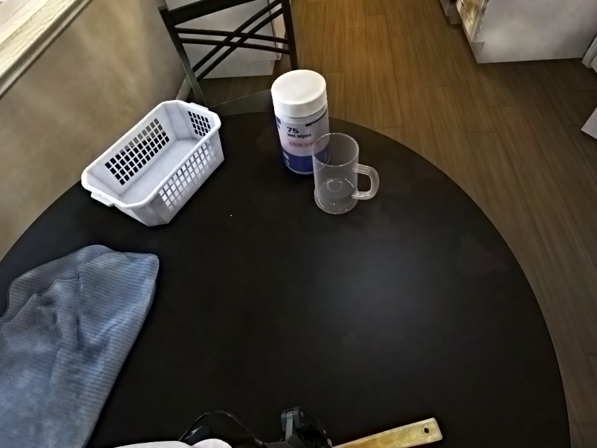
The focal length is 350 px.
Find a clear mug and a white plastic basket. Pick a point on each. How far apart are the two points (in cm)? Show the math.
Clear mug: at (338, 169), depth ≈ 61.2 cm
White plastic basket: at (154, 194), depth ≈ 67.5 cm
Difference in the image plane ≈ 34.8 cm
Depth difference = 67.5 − 61.2 = 6.3 cm
Straight-line distance = √(difference in the image plane² + depth difference²) = √(34.8² + 6.3²) = 35.4 cm
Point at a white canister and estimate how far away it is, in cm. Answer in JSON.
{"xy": [291, 97], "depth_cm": 65.1}
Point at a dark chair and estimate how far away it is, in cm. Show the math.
Location: (227, 0)
Edge pixels: (179, 58), (293, 26)
Apparent size = √((293 − 179)² + (58 − 26)²) = 118 px
Real size ≈ 44.0 cm
Depth = focal length × real size ÷ apparent size = 350 × 44.0 ÷ 118 = 130.5 cm
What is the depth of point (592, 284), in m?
1.26
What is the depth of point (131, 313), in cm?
63.3
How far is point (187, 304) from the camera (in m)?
0.64
